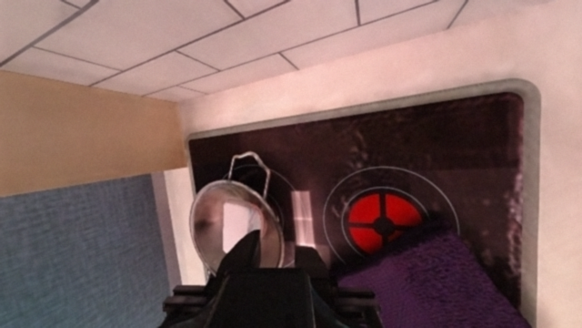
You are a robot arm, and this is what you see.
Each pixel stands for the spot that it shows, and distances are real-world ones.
Operator: How far is it from the spot at 506,209 over to the spot at 318,225? Reply in plain English.
Robot: The 3D distance between the spot at 506,209 and the spot at 318,225 comes to 12 centimeters.
Operator: Quick one: how much further out is the spot at 318,225 than the spot at 471,141? Reply in plain English.
Robot: Compared with the spot at 471,141, the spot at 318,225 is farther from the lens by 5 centimeters.
Operator: How much farther from the viewer is the spot at 232,59 than the spot at 115,32? Reply in plain English.
Robot: The extra depth of the spot at 232,59 over the spot at 115,32 is 4 centimeters.
Operator: Not the pixel distance, the real one: how far is the spot at 232,59 from the spot at 471,141? Reply in plain English.
Robot: The spot at 232,59 and the spot at 471,141 are 16 centimeters apart.
Operator: how far the spot at 116,248 from the spot at 115,286
Reply in plain English.
Robot: The spot at 115,286 lies at a distance from the spot at 116,248 of about 5 centimeters.
